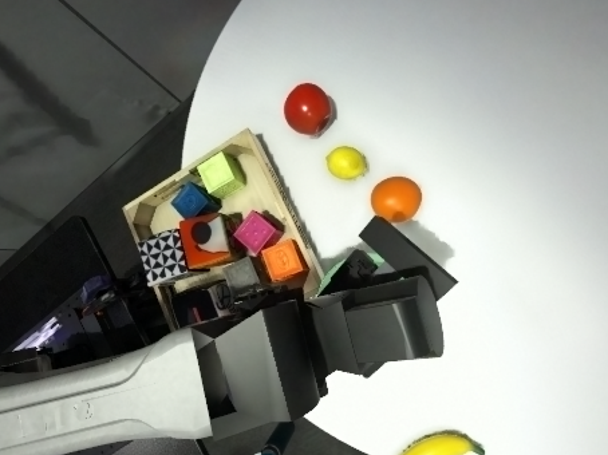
The depth of the orange-red picture block seen at 209,237 is 49.3 centimeters.
The depth of the red toy apple seen at 304,110 is 50.3 centimeters.
The depth of point 441,3 is 55.3 centimeters.
The depth of point 134,293 is 59.7 centimeters.
